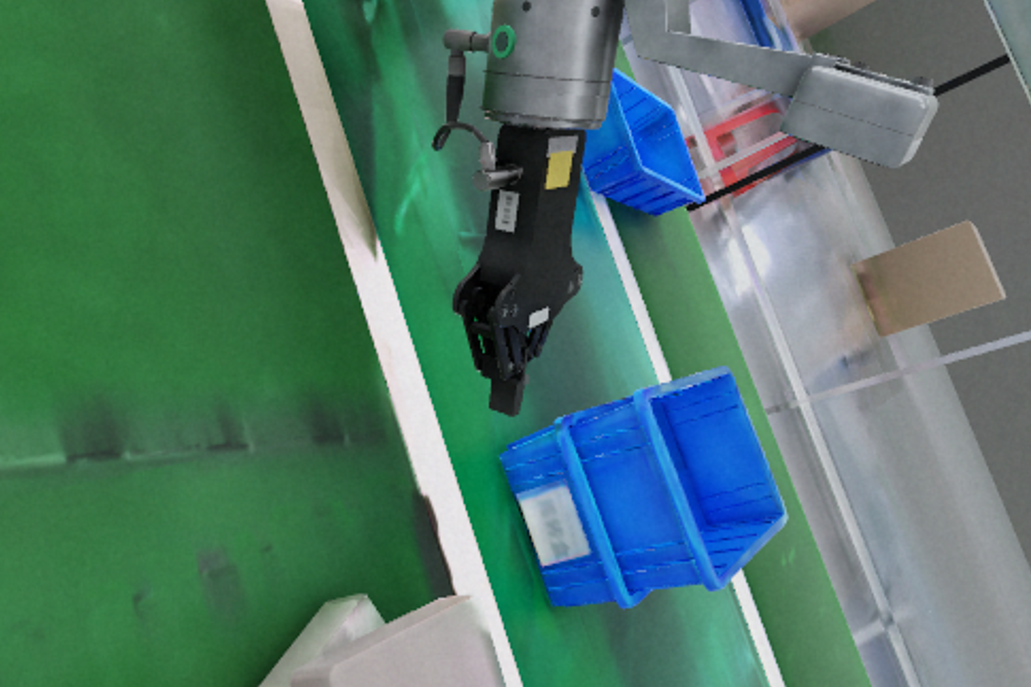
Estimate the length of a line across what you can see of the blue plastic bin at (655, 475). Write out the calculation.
Real size ~ 13.5 cm
Edges: (647, 387), (720, 588)
Apparent size = sqrt((720 - 647)**2 + (588 - 387)**2) = 214 px
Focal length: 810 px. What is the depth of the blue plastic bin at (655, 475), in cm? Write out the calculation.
Depth = focal length * real size / apparent size = 810 * 13.5 / 214 = 51.1 cm
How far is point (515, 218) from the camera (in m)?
0.374
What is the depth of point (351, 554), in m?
0.464
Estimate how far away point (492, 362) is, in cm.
40.4
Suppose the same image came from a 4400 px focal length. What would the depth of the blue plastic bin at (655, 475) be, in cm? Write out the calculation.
Depth = focal length * real size / apparent size = 4400 * 13.5 / 214 = 277.6 cm
